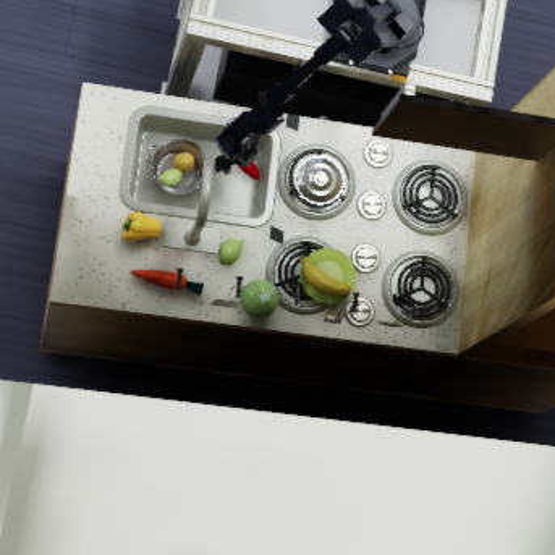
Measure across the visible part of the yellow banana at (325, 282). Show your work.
True size ~ 8.5 cm
Opposite edges: (302, 267), (344, 294)
Apparent size = sqrt((344 - 302)**2 + (294 - 267)**2) = 50 px
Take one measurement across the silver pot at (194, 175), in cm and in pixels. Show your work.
True size ~ 9.9 cm
Opposite edges: (166, 140), (191, 190)
Apparent size = sqrt((191 - 166)**2 + (190 - 140)**2) = 56 px
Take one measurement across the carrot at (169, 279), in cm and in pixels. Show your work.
True size ~ 12.7 cm
Opposite edges: (131, 270), (203, 288)
Apparent size = sqrt((203 - 131)**2 + (288 - 270)**2) = 74 px
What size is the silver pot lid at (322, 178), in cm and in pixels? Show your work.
True size ~ 8.7 cm
Opposite edges: (297, 191), (341, 169)
Apparent size = sqrt((341 - 297)**2 + (191 - 169)**2) = 49 px
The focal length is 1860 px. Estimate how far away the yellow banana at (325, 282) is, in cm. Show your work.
Distance from the camera = focal length * true size / apparent size = 1860 * 8.5 / 50 = 316.2 cm
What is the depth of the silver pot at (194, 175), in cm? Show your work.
Distance from the camera = focal length * true size / apparent size = 1860 * 9.9 / 56 = 328.8 cm
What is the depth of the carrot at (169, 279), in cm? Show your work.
Distance from the camera = focal length * true size / apparent size = 1860 * 12.7 / 74 = 319.2 cm
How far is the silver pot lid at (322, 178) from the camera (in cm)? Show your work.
Distance from the camera = focal length * true size / apparent size = 1860 * 8.7 / 49 = 330.2 cm
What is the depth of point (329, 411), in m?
3.774
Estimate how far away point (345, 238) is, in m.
3.288
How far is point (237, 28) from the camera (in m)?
3.318
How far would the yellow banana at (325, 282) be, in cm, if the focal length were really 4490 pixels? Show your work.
Distance from the camera = focal length * true size / apparent size = 4490 * 8.5 / 50 = 763.3 cm
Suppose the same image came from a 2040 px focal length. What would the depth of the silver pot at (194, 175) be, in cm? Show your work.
Distance from the camera = focal length * true size / apparent size = 2040 * 9.9 / 56 = 360.6 cm
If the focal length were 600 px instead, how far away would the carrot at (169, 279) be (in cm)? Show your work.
Distance from the camera = focal length * true size / apparent size = 600 * 12.7 / 74 = 103.0 cm
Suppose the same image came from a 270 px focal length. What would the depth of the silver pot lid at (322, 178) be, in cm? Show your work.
Distance from the camera = focal length * true size / apparent size = 270 * 8.7 / 49 = 47.9 cm
